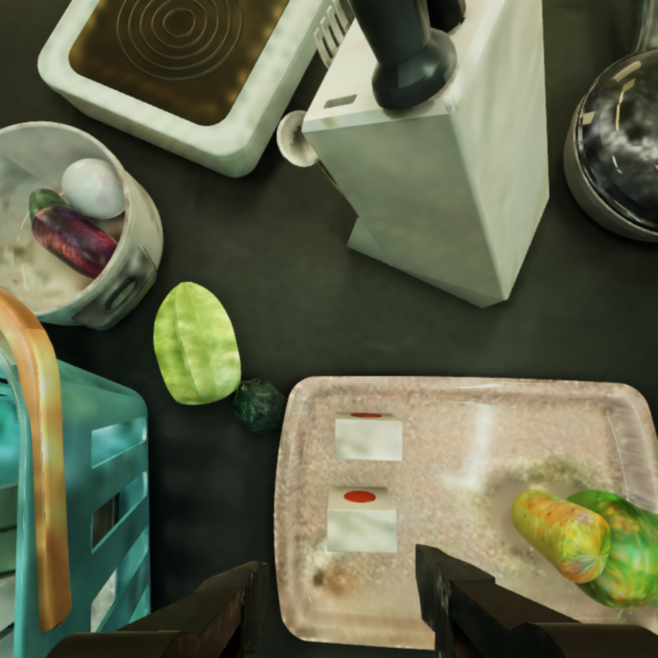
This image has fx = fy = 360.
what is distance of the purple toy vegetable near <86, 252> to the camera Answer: 210 mm.
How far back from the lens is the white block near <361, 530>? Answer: 178 mm.
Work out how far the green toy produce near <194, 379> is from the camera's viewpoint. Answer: 191 mm.
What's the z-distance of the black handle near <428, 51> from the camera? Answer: 96 mm.
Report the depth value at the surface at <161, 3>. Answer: 231 mm.
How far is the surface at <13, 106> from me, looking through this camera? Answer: 264 mm.
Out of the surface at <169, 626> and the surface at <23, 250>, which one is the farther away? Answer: The surface at <23, 250>.
